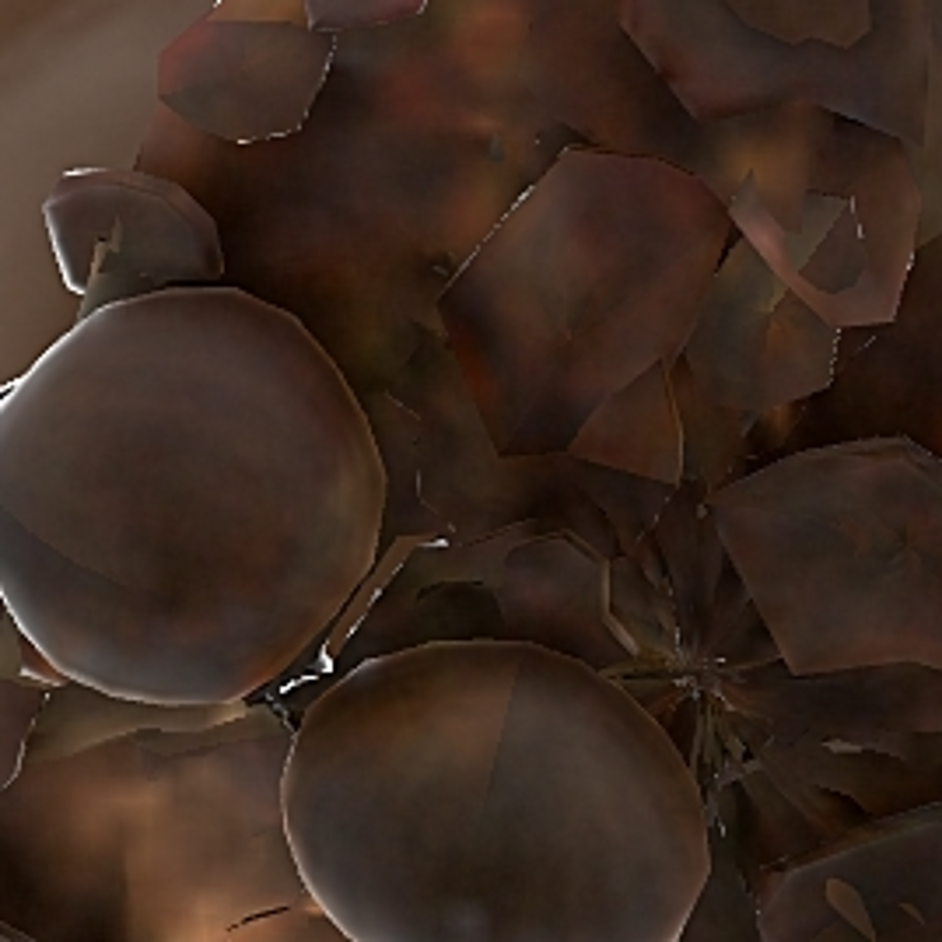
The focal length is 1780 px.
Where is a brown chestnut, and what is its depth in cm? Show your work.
Position in the image: (474, 856)
Endpoints: (283, 817), (702, 817)
Size in the image = 702 - 283 = 419 px
Actual size ≈ 2.8 cm
Distance = focal length * actual size / size in the image = 1780 * 2.8 / 419 = 11.9 cm
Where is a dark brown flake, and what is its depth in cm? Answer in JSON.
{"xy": [796, 544], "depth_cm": 11.6}
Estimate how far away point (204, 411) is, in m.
0.11
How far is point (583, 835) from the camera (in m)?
0.11
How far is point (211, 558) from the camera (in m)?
0.11
